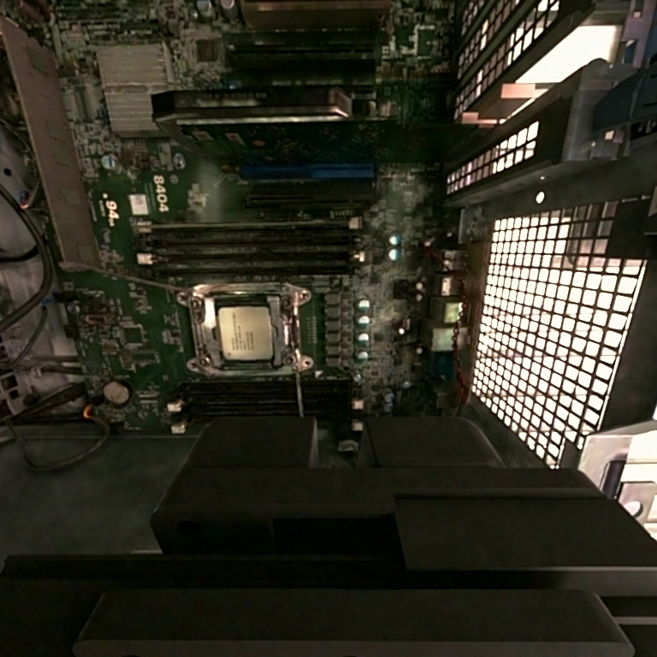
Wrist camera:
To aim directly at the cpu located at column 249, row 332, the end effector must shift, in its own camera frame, up.
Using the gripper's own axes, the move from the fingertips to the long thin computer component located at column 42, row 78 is 17 centimeters left, 20 centimeters up and 11 centimeters forward.
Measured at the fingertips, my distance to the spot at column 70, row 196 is 24 centimeters.
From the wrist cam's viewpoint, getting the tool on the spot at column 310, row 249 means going up.
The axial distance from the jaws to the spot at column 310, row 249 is 10 centimeters.
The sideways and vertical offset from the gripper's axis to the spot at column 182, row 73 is 9 centimeters left and 20 centimeters up.
